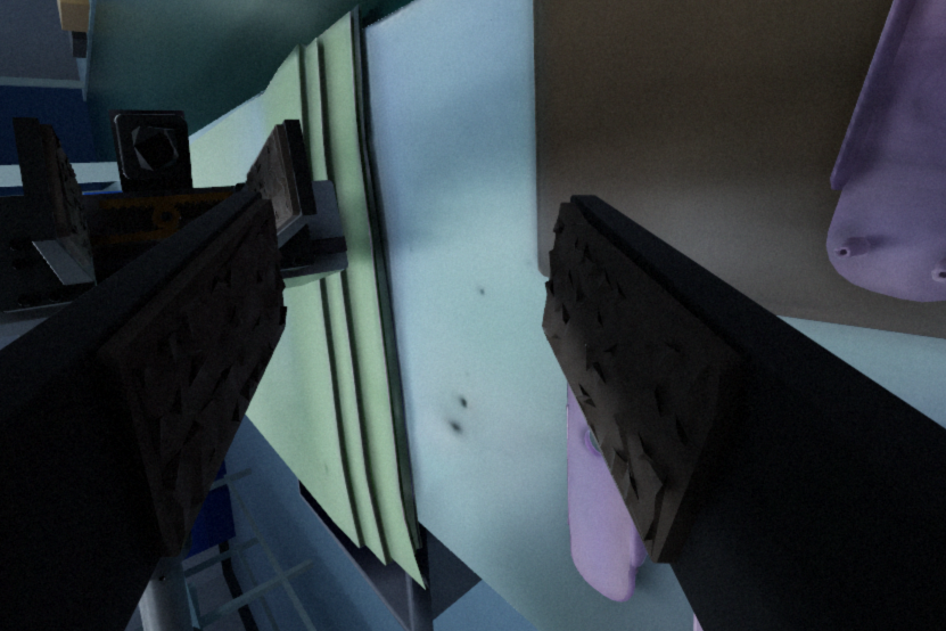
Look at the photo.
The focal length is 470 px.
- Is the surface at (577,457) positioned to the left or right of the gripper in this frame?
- Right.
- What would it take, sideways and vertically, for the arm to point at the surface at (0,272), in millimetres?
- 133 mm to the left, 30 mm down.
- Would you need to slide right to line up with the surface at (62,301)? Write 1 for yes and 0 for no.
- 0
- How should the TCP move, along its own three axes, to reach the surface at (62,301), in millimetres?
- 118 mm to the left, 42 mm down, 63 mm forward.
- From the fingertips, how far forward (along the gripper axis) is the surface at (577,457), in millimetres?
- 62 mm.
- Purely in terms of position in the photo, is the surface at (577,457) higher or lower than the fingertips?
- Lower.
